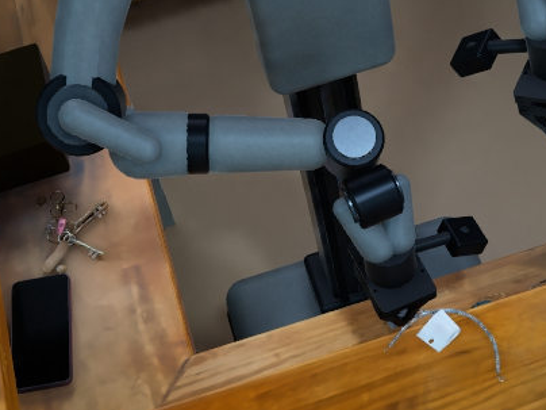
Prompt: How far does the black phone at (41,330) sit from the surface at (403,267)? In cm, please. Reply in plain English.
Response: Going straight from the surface at (403,267) to the black phone at (41,330) covers 49 cm.

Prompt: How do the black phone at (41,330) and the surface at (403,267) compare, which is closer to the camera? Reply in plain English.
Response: Looking at the black phone at (41,330) and the surface at (403,267), the camera sits closer to the surface at (403,267).

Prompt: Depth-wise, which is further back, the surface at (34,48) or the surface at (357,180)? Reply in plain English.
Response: Of the two, the surface at (34,48) and the surface at (357,180), the farther is the surface at (34,48).

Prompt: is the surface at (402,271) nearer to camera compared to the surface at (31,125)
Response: yes

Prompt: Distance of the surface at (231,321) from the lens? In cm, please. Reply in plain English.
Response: The surface at (231,321) lies at roughly 237 cm from the camera.

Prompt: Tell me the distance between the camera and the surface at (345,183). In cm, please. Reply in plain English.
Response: The distance from the camera to the surface at (345,183) comes out to 133 cm.

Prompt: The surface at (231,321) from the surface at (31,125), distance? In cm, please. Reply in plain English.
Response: In the real scene, the surface at (231,321) and the surface at (31,125) are separated by 76 cm, point to point.

